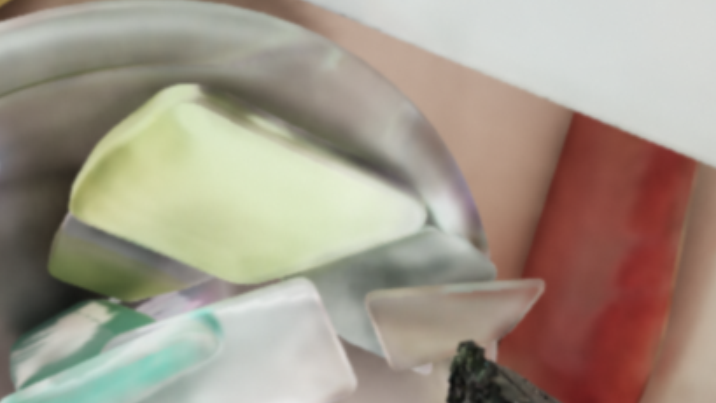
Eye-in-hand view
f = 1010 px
What's the straight-line gap from fingertip to the pale yellow-green block at [207, 146]? Measure in m. Leave out the unit.
Answer:
0.048
What's the left-right separation from the fingertips to the white teal slab at [154, 402]? Measure in m.
Answer:
0.010 to the left
Tell me the sideways offset of point [524, 20] relative to the end effector. Measure in m.
Answer:
0.052 to the right
Left of the end effector or right of it, where's point [300, 51]?
Answer:
right
Along the tool's pointing axis, how far past the tip is the white teal slab at [154, 402]? Measure in m. Leave out the unit.
Answer:
0.034
